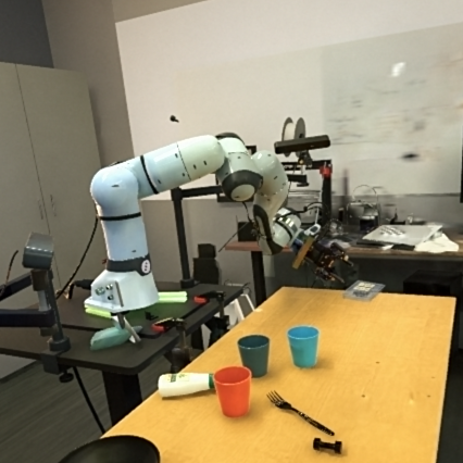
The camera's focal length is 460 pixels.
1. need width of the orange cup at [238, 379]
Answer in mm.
Looks like 67 millimetres.
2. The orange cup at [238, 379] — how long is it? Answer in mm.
About 103 millimetres.
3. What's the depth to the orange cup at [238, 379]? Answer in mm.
Maybe 974 millimetres.
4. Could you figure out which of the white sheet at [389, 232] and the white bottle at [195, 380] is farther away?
Farther: the white sheet
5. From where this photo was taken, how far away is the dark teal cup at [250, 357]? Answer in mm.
Its depth is about 1059 millimetres.
